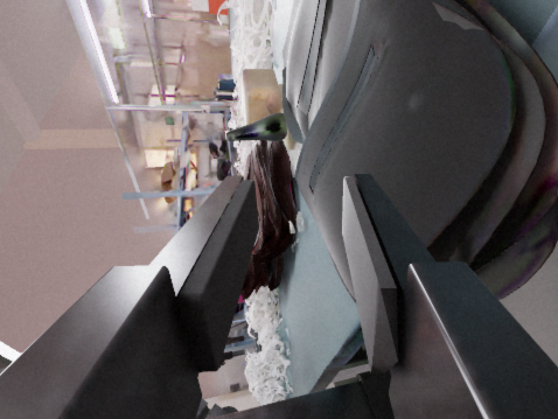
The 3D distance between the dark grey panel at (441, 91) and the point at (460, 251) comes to 10.2 cm.
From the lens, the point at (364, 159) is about 25.9 cm away.
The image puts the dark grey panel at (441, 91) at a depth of 17.8 cm.
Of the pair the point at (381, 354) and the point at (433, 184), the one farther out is the point at (433, 184).
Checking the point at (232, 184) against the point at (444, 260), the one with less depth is the point at (232, 184).
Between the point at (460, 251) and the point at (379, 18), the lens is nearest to the point at (460, 251).
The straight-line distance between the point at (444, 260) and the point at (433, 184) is 5.5 cm.
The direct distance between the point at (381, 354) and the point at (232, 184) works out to 4.7 cm.
